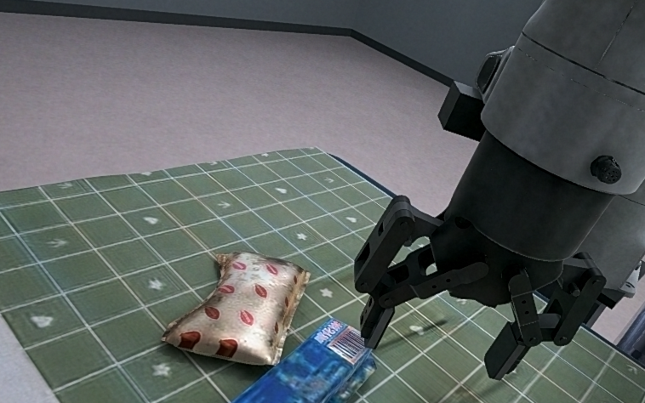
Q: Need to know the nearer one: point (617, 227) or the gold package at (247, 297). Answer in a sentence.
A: The closer one is the gold package at (247, 297).
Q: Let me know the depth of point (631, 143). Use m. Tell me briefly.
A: About 0.218 meters.
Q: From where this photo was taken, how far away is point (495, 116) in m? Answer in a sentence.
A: I'd say 0.251 meters.
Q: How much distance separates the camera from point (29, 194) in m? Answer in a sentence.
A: The camera is 0.587 meters from point (29, 194).
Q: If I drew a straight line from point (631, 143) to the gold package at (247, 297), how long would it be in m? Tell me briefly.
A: roughly 0.362 meters
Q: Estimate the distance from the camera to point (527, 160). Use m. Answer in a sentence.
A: The camera is 0.244 meters from point (527, 160).
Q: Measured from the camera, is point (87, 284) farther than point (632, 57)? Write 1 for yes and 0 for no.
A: 1
